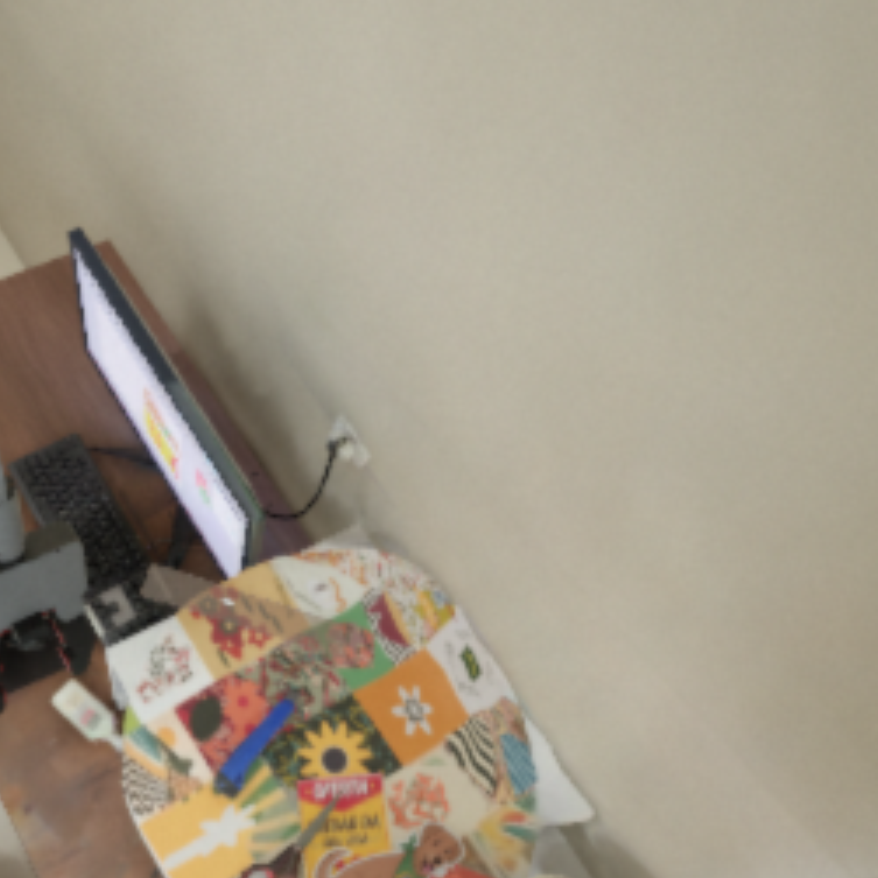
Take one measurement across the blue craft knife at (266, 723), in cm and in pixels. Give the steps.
Physical size ≈ 13.6 cm
Edge pixels: (229, 779), (288, 693)
Size in pixels = √((288 - 229)² + (779 - 693)²) = 104 px
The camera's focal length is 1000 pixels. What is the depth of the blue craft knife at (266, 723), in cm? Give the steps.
Depth = focal length · physical size / size in pixels = 1000 · 13.6 / 104 = 130.8 cm
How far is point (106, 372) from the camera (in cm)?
172.8
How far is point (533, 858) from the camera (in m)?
1.303
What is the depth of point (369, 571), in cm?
145.3
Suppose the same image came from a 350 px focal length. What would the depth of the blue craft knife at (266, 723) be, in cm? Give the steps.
Depth = focal length · physical size / size in pixels = 350 · 13.6 / 104 = 45.8 cm
